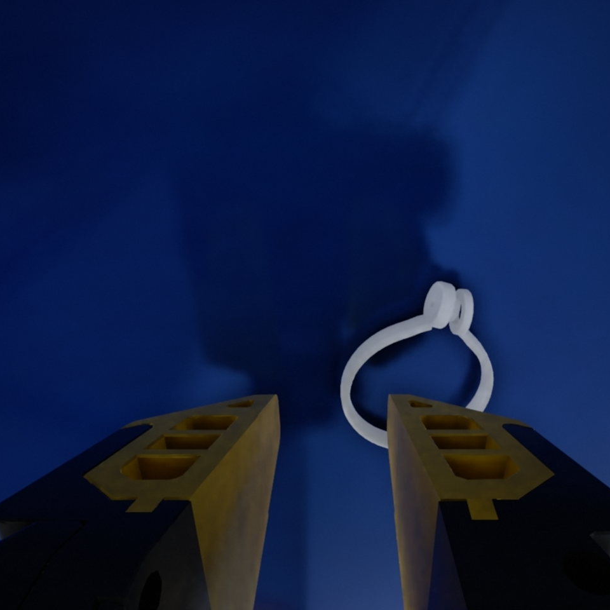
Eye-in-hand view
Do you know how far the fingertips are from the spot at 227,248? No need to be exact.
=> Around 2 in, I'd say.
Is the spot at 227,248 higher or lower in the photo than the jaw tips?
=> The spot at 227,248 is higher in the photo.
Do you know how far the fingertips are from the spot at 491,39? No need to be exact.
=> Around 4 in, I'd say.
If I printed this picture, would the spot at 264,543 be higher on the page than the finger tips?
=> No.
